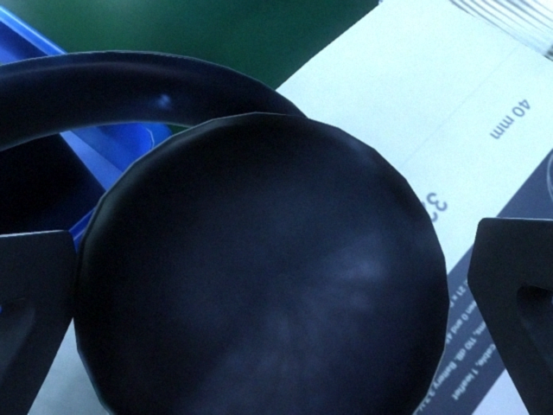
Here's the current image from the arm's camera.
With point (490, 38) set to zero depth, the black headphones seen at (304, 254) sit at -133 mm.
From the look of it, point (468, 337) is 150 mm from the camera.
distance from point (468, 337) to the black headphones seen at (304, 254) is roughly 113 mm
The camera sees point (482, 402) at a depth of 141 mm.
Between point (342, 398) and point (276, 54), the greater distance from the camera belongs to point (276, 54).
